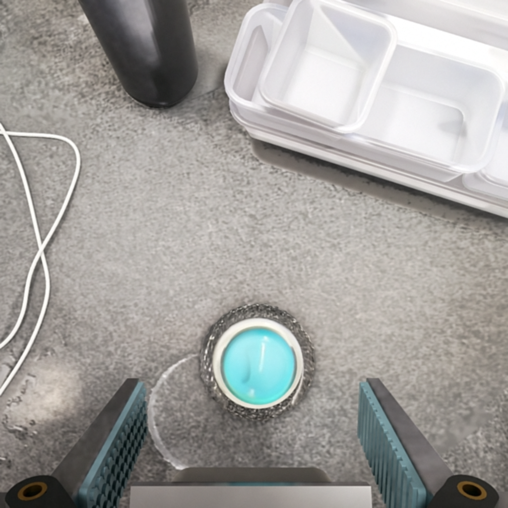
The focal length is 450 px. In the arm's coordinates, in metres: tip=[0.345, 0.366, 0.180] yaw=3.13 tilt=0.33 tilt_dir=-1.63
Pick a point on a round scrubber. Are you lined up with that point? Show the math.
Round scrubber: pixel (261, 380)
Spot straight below the gripper: (250, 365)
Offset right in the picture ≈ 0.008 m
Offset up in the picture ≈ -0.010 m
Picture right, in the arm's axes = (cos(yaw), sin(yaw)) = (cos(3.13), sin(3.13)) = (-1.000, 0.012)
Picture up, in the arm's axes = (-sin(yaw), cos(yaw)) = (-0.012, -1.000)
Move = offset right × picture right + offset up × picture up = 0.008 × (-1.000, 0.012) + (-0.010) × (-0.012, -1.000) = (-0.008, 0.010) m
Goal = tip + move = (0.345, 0.366) + (-0.008, 0.010) = (0.337, 0.376) m
Length of the move = √((-0.008)² + 0.010²) = 0.013 m
Lined up (within 0.02 m)? 0.013 < 0.02, so yes
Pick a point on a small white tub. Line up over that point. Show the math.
Small white tub: pixel (319, 54)
Spot straight below the gripper: (250, 365)
Offset right in the picture ≈ 0.053 m
Offset up in the picture ≈ 0.234 m
Picture right, in the arm's axes = (cos(yaw), sin(yaw)) = (cos(3.13), sin(3.13)) = (-1.000, 0.012)
Picture up, in the arm's axes = (-sin(yaw), cos(yaw)) = (-0.012, -1.000)
Move = offset right × picture right + offset up × picture up = 0.053 × (-1.000, 0.012) + 0.234 × (-0.012, -1.000) = (-0.056, -0.233) m
Goal = tip + move = (0.345, 0.366) + (-0.056, -0.233) = (0.289, 0.133) m
Length of the move = √((-0.056)² + (-0.233)²) = 0.240 m
Lined up to begin with (within 0.02 m)? 0.240 ≥ 0.02, so no
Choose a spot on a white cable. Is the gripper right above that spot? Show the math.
White cable: pixel (18, 161)
Spot straight below the gripper: (250, 365)
Offset right in the picture ≈ -0.194 m
Offset up in the picture ≈ 0.162 m
Picture right, in the arm's axes = (cos(yaw), sin(yaw)) = (cos(3.13), sin(3.13)) = (-1.000, 0.012)
Picture up, in the arm's axes = (-sin(yaw), cos(yaw)) = (-0.012, -1.000)
Move = offset right × picture right + offset up × picture up = -0.194 × (-1.000, 0.012) + 0.162 × (-0.012, -1.000) = (0.192, -0.164) m
Goal = tip + move = (0.345, 0.366) + (0.192, -0.164) = (0.537, 0.202) m
Length of the move = √(0.192² + (-0.164)²) = 0.253 m
Lined up (within 0.02 m)? 0.253 ≥ 0.02, so no
